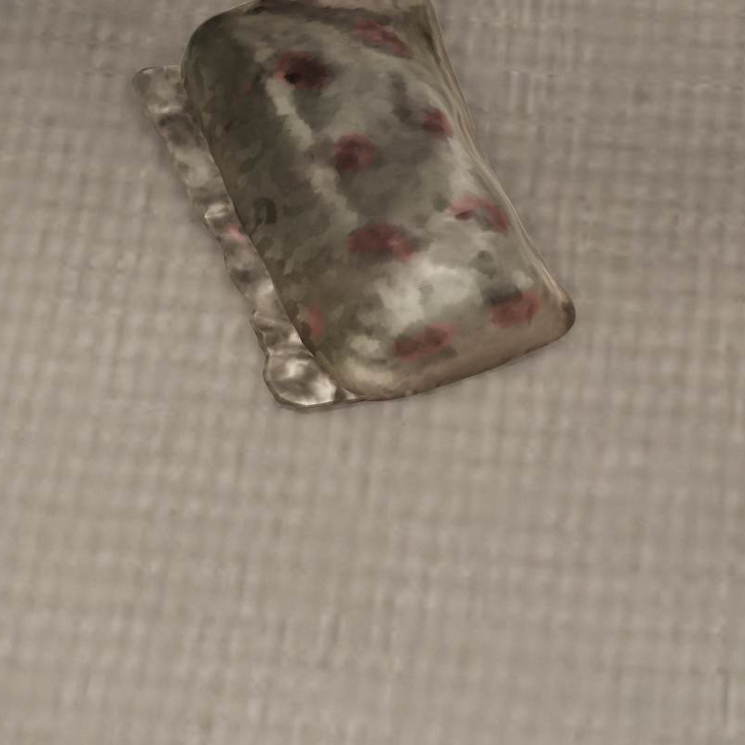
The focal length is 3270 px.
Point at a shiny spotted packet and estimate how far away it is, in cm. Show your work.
Position in the image: (253, 115)
Edges: (222, 250), (477, 136)
Size in the image = √((477 - 222)² + (250 - 136)²) = 279 px
Physical size ≈ 9.2 cm
Depth = focal length · physical size / size in the image = 3270 · 9.2 / 279 = 107.8 cm
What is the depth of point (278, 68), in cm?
106.3
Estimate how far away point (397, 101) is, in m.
1.05
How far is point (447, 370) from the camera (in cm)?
103.0
